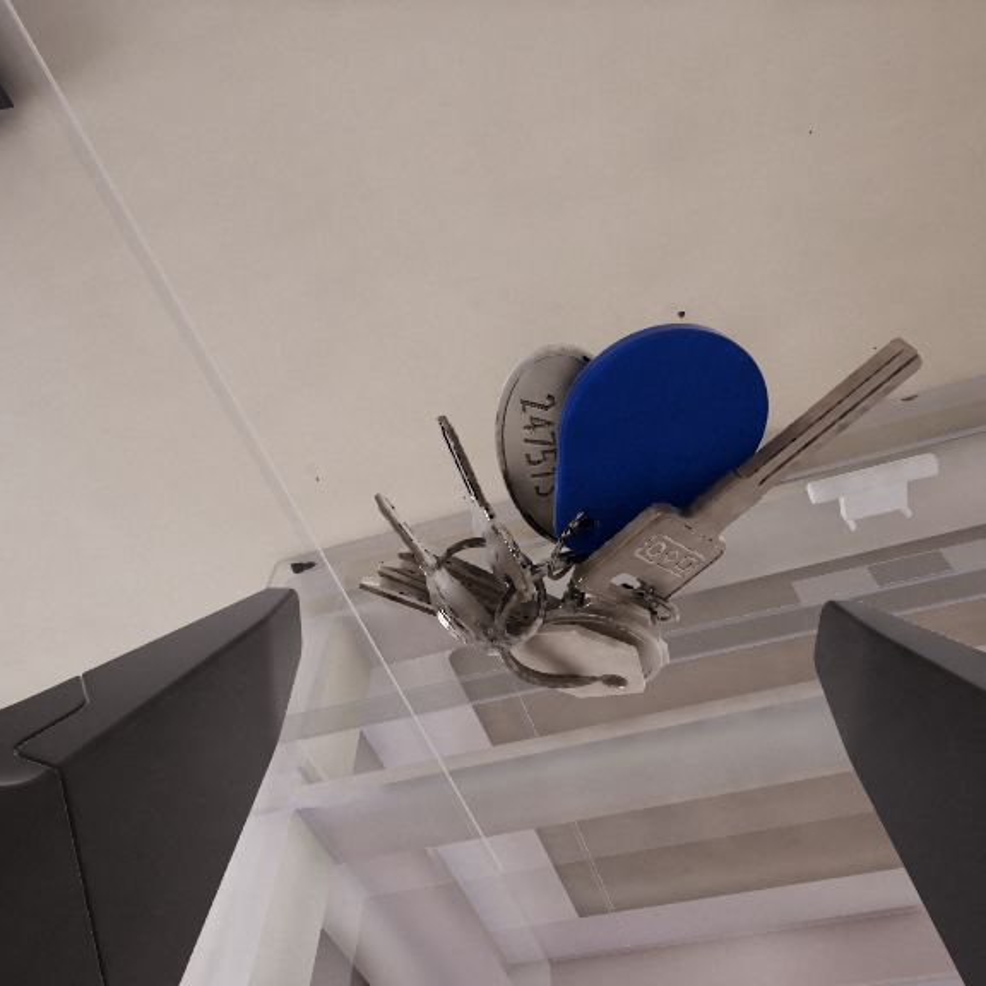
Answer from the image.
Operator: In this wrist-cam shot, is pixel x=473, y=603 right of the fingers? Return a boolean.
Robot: false
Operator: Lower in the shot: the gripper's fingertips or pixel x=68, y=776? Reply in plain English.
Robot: In the shot, pixel x=68, y=776 appears lower than the gripper's fingertips.
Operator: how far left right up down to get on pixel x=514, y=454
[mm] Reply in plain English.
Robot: Lining the jaws up with pixel x=514, y=454 requires a translation of 6 mm to the left and 19 mm up.
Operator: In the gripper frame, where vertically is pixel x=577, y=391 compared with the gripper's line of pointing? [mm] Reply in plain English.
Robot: The TCP, moving up or down in the tool frame to center on pixel x=577, y=391, needs to go 31 mm up.
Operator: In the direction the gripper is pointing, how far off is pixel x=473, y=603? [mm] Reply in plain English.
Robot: The along-axis distance from the fingertips to pixel x=473, y=603 works out to 18 mm.
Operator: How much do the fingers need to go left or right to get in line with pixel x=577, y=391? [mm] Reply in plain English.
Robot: Relative to the jaws, the side-to-side position of pixel x=577, y=391 is 3 mm to the right.
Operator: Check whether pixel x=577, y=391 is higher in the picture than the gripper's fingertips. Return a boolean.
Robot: True.
